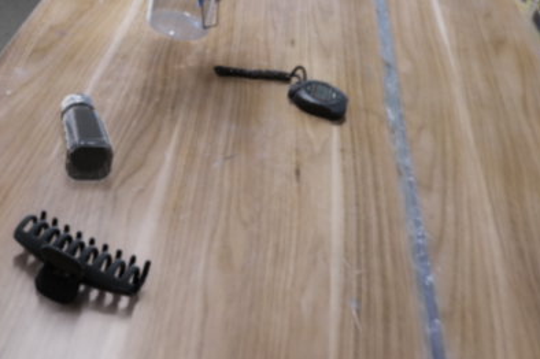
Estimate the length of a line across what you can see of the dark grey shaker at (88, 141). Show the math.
Physical span: about 4.7 cm
Edge pixels: (61, 144), (109, 139)
Span in pixels = sqrt((109 - 61)^2 + (144 - 139)^2) = 48 px
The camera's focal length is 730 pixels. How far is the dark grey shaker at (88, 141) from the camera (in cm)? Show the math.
Distance from the camera = focal length * physical span / span in pixels = 730 * 4.7 / 48 = 71.5 cm
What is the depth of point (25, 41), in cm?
85.3
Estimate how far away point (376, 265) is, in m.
0.679
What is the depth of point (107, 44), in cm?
88.6
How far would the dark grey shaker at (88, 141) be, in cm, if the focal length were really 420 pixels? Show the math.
Distance from the camera = focal length * physical span / span in pixels = 420 * 4.7 / 48 = 41.1 cm
